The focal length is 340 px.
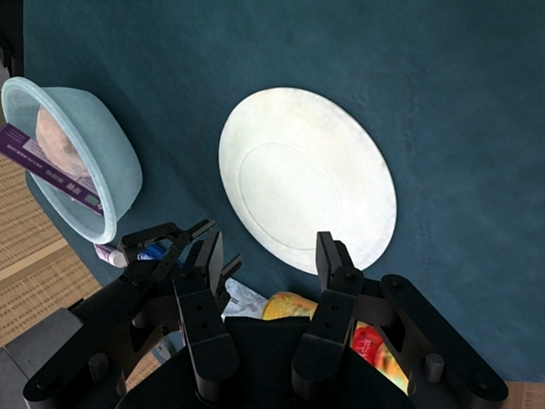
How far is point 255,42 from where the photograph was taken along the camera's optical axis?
11.45 inches

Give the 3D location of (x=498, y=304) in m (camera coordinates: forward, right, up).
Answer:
(0.270, 0.182, -0.080)

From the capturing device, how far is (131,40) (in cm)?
38.9

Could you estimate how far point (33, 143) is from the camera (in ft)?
1.65

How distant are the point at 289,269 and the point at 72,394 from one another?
12.84 inches

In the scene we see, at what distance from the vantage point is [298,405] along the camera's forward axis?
0.09 metres

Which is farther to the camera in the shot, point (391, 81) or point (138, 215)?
point (138, 215)

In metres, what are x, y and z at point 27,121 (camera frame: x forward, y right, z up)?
(0.540, -0.394, 0.133)

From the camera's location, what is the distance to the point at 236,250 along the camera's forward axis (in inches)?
18.29

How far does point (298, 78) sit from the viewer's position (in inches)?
11.12

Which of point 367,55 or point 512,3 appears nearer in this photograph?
point 512,3

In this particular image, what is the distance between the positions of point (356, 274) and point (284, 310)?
0.851ft

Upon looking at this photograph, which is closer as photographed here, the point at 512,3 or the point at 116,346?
the point at 116,346

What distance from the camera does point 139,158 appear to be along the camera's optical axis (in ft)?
1.66

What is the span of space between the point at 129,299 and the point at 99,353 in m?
0.03

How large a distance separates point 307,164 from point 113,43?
11.89 inches

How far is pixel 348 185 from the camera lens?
283mm
